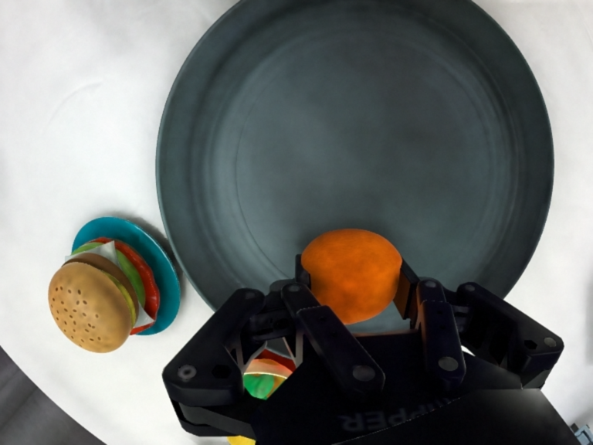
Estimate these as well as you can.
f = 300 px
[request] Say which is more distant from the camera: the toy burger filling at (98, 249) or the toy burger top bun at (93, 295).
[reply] the toy burger filling
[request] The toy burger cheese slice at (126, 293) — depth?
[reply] about 0.156 m
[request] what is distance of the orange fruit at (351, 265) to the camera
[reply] about 0.135 m
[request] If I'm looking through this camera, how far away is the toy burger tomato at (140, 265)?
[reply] about 0.180 m
